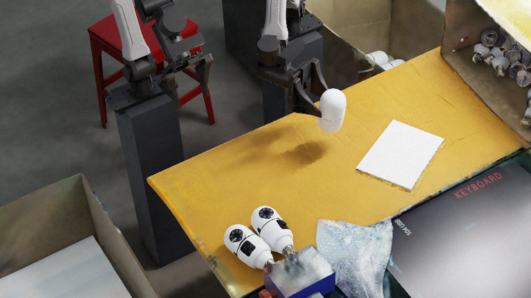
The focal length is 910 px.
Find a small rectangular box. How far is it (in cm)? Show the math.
Position in the image: (317, 272)
Endpoints: (275, 291), (328, 263)
Size in pixels = √((328 − 275)² + (291 − 263)²) = 60 px
True size ≈ 13.8 cm
Depth = focal length × true size ÷ size in pixels = 910 × 13.8 ÷ 60 = 209.3 cm
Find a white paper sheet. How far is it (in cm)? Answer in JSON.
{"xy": [390, 160], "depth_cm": 236.6}
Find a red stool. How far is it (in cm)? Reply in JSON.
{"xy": [110, 41], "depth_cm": 311.3}
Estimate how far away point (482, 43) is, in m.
2.685
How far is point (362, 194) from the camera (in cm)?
229.7
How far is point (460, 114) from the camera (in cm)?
248.7
